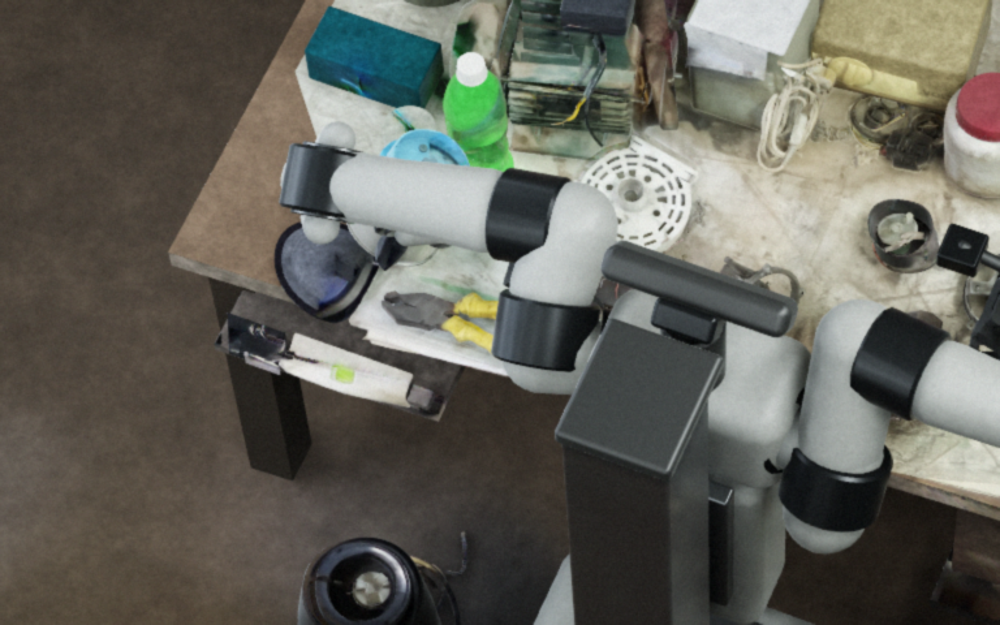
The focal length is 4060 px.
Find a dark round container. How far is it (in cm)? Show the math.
Position in the image: (925, 248)
Opposite edges: (894, 199), (913, 273)
Size in the image = √((913 - 894)² + (273 - 199)²) = 76 px
True size ≈ 8.3 cm
Depth = focal length × true size / size in the image = 4060 × 8.3 / 76 = 443.4 cm
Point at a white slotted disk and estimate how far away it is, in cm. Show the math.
Position in the image: (638, 225)
Opposite edges: (590, 168), (686, 223)
Size in the image = √((686 - 590)² + (223 - 168)²) = 111 px
True size ≈ 12.4 cm
Depth = focal length × true size / size in the image = 4060 × 12.4 / 111 = 453.5 cm
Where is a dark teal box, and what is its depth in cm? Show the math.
Position in the image: (366, 54)
Opposite edges: (311, 39), (438, 82)
Size in the image = √((438 - 311)² + (82 - 39)²) = 134 px
True size ≈ 14.9 cm
Depth = focal length × true size / size in the image = 4060 × 14.9 / 134 = 451.4 cm
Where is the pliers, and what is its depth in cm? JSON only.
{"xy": [418, 314], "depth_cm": 433.9}
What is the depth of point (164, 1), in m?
5.257
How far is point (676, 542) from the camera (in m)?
3.658
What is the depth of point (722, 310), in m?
3.611
